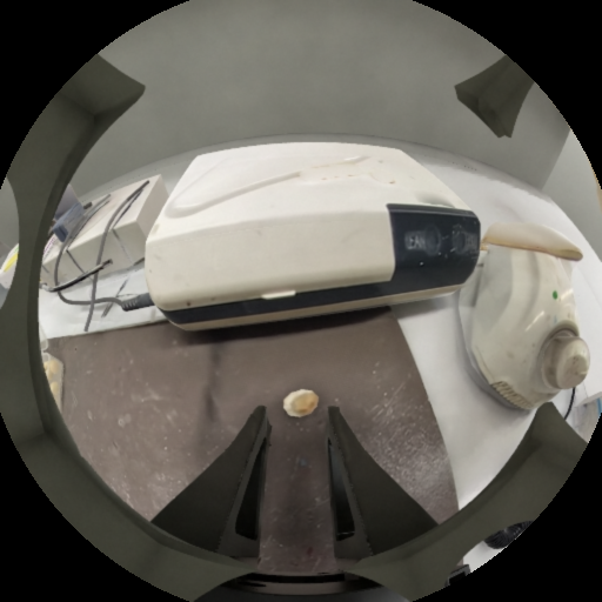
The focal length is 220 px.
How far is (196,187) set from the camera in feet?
0.34

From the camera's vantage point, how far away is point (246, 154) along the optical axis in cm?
13.3

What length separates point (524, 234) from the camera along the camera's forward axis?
107 millimetres

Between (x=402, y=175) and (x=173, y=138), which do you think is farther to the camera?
(x=173, y=138)

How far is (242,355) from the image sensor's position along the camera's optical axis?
123 mm

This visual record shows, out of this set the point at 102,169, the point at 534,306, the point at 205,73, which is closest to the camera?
the point at 534,306

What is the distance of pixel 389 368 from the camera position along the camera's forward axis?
11.9 cm

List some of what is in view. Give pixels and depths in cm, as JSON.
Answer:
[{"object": "grey cable", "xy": [124, 303], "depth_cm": 11.1}, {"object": "rounded white machine", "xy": [528, 303], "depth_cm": 7.9}]

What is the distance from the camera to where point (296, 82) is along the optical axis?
10.97 inches

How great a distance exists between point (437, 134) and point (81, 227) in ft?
2.46

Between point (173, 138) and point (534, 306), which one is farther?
point (173, 138)

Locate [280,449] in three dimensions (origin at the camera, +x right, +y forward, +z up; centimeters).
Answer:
(-1.1, 9.5, -7.6)

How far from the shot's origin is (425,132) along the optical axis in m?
0.39

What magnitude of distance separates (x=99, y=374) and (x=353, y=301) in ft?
0.60

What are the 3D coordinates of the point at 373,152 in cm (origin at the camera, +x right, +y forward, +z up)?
(5.8, 14.4, 12.0)

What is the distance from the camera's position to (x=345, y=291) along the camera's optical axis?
4.33 inches

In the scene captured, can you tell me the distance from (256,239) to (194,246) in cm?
2.7

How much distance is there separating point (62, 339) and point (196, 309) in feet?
0.57
